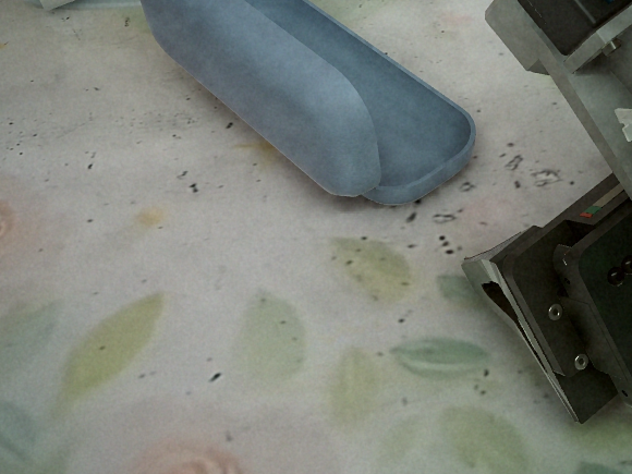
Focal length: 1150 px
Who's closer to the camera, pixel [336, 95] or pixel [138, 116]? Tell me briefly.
Pixel [336, 95] is nearer the lens.

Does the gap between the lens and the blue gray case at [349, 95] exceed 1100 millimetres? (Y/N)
N

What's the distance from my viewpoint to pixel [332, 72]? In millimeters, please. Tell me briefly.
Estimated at 430 millimetres.

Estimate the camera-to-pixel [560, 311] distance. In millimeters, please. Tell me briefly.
367 millimetres.

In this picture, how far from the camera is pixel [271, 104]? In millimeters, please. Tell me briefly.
That's 453 millimetres.

